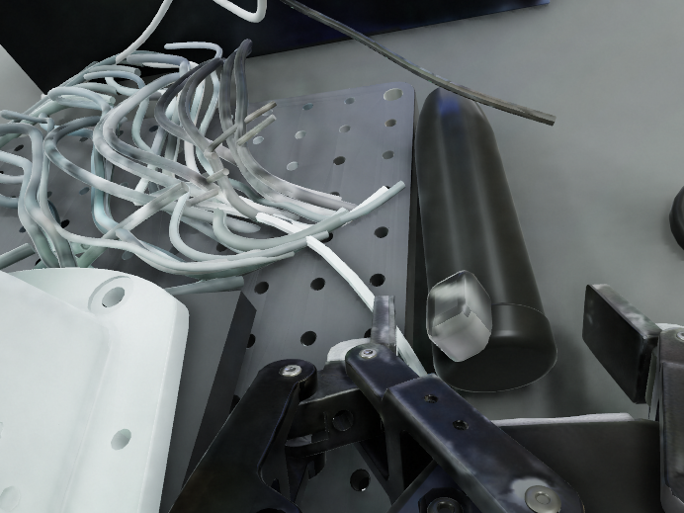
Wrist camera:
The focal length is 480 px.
Estimate the real-world distance between the black cylinder near [491, 290] and the spot at pixel [377, 453]. 64 mm
Quick one: the spot at pixel [400, 503] or the black cylinder near [491, 290], which is farther out from the camera? the black cylinder near [491, 290]
What's the range from the camera to the spot at pixel [406, 266]? 195 mm
